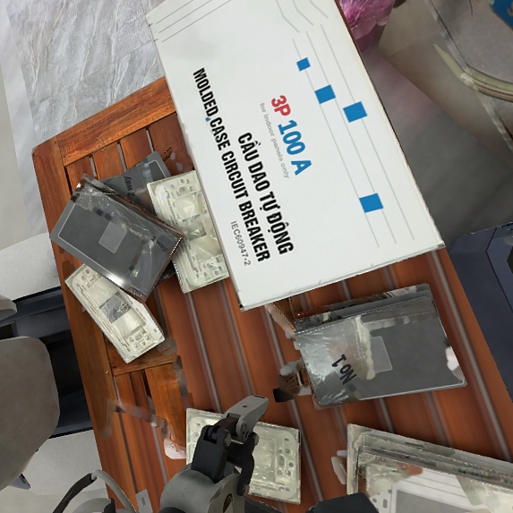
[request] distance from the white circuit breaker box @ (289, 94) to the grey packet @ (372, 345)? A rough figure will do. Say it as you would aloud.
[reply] Twenty-three centimetres.
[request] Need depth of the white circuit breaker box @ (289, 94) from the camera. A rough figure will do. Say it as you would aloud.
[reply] Twenty-five centimetres.
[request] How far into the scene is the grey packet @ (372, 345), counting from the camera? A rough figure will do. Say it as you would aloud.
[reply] Twenty-seven centimetres.
